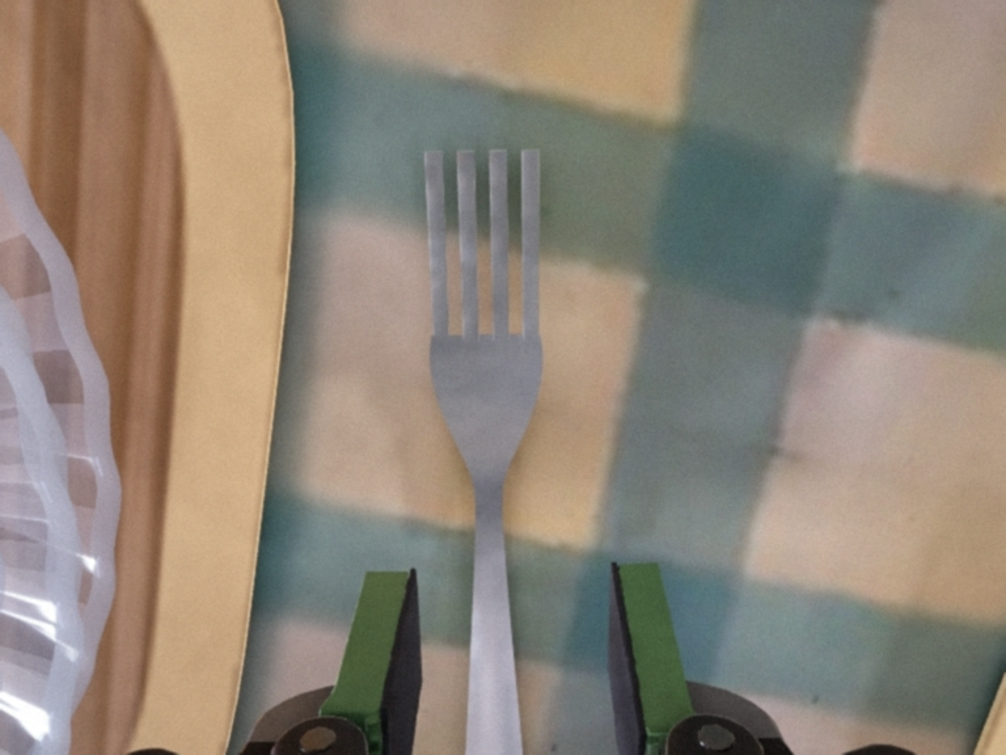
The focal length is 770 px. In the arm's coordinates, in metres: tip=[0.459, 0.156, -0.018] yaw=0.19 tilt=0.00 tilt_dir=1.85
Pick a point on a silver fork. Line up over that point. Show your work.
Silver fork: pixel (482, 412)
Where the gripper would land: (511, 570)
Gap right in the image ≈ -0.005 m
Gap up in the image ≈ 0.037 m
Image right, in the arm's axes = (cos(yaw), sin(yaw)) = (cos(0.19), sin(0.19)) = (0.982, 0.189)
Image up, in the arm's axes = (-sin(yaw), cos(yaw)) = (-0.189, 0.982)
Move = gap right × image right + gap up × image up = -0.005 × (0.982, 0.189) + 0.037 × (-0.189, 0.982) = (-0.012, 0.035) m
New position = tip + move = (0.459, 0.156) + (-0.012, 0.035) = (0.447, 0.191) m
Length of the move = √((-0.012)² + 0.035²) = 0.037 m
Lined up already (within 0.02 m)? 0.037 ≥ 0.02, so no
